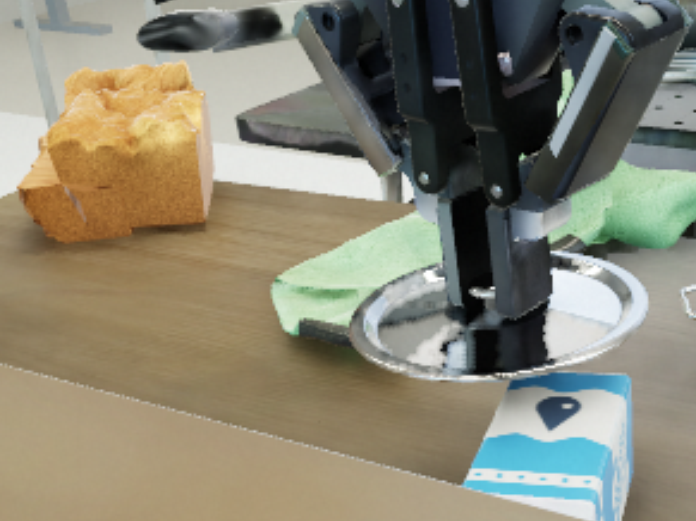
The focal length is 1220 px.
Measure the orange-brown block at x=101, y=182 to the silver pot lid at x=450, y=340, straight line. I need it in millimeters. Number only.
350
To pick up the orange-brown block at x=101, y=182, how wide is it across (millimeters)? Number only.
102
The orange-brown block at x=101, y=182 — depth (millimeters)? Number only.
666
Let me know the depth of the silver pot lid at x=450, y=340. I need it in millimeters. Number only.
386
